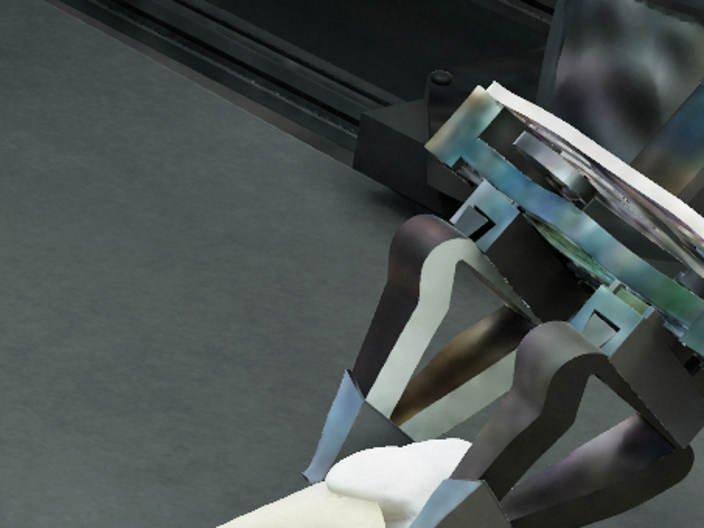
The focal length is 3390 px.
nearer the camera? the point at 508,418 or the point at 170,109 The point at 508,418
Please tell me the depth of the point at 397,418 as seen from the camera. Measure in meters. 0.903 m
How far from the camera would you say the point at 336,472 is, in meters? 0.864 m
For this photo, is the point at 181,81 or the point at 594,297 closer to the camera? The point at 594,297
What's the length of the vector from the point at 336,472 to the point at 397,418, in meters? 0.044 m
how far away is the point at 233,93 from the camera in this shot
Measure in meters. 1.297 m
